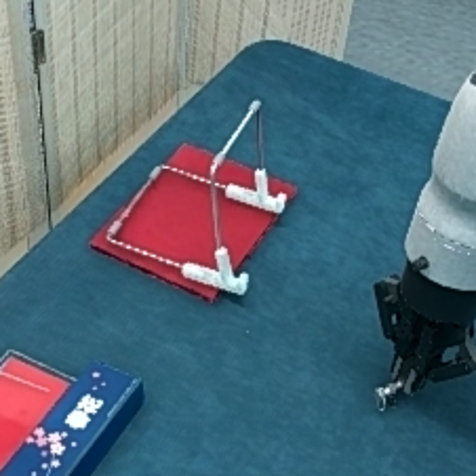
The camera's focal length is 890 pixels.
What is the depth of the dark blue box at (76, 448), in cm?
80.3
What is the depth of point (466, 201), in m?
0.664
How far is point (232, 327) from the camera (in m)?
0.935
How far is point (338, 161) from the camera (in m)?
1.151
